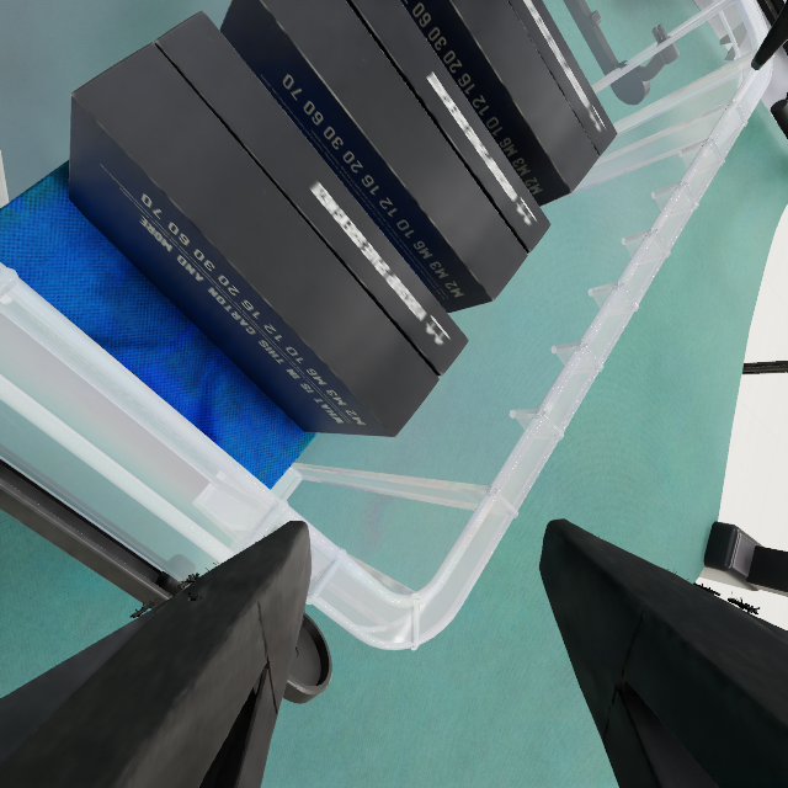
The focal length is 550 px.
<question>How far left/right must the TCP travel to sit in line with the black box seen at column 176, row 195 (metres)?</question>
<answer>0.073 metres left, more or less.</answer>
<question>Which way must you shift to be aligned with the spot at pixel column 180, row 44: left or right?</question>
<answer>The answer is left.</answer>
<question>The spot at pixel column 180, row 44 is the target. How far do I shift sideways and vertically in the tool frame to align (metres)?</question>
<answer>To line the gripper up with the spot at pixel column 180, row 44 in its own frame, it should move 0.072 metres left and 0.080 metres up.</answer>
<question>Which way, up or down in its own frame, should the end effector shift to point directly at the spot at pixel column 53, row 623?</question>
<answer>In the end effector's frame, the vertical direction toward the spot at pixel column 53, row 623 is down.</answer>
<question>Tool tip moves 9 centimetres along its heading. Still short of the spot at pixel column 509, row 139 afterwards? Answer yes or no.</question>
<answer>yes</answer>
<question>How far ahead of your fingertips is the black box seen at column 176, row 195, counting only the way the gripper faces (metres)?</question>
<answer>Still 0.106 metres.</answer>
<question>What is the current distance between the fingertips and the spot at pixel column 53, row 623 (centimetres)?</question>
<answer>The fingertips are 23.0 centimetres from the spot at pixel column 53, row 623.</answer>
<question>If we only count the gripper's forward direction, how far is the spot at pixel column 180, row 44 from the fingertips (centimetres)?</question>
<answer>Looks like 13.0 centimetres.</answer>
